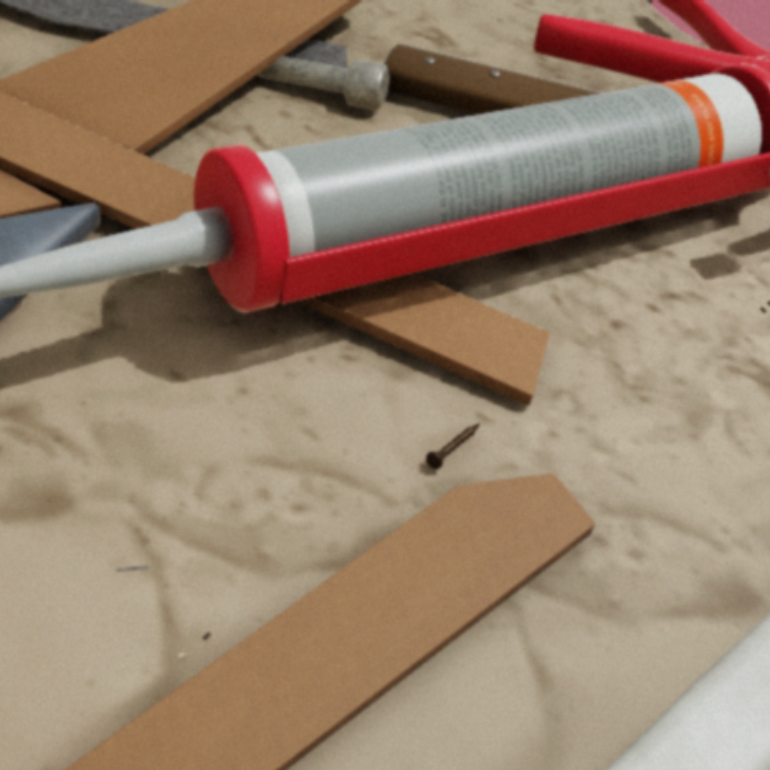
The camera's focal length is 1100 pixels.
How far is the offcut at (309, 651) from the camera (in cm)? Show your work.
Real size ≈ 3.5 cm
Opposite edges: (282, 613), (356, 716)
Apparent size = √((356 - 282)² + (716 - 613)²) = 127 px
Distance = focal length · real size / apparent size = 1100 · 3.5 / 127 = 30.3 cm
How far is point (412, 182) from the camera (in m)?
0.370
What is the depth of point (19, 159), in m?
0.425
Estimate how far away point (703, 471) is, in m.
0.367
